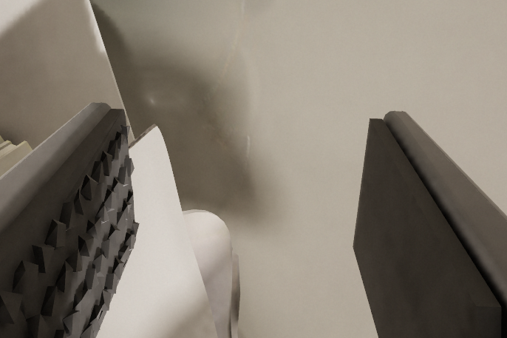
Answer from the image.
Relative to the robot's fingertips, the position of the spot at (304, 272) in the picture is lower.
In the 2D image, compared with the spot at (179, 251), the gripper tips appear higher.
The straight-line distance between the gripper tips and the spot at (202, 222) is 80mm.
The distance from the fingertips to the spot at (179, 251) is 70mm.
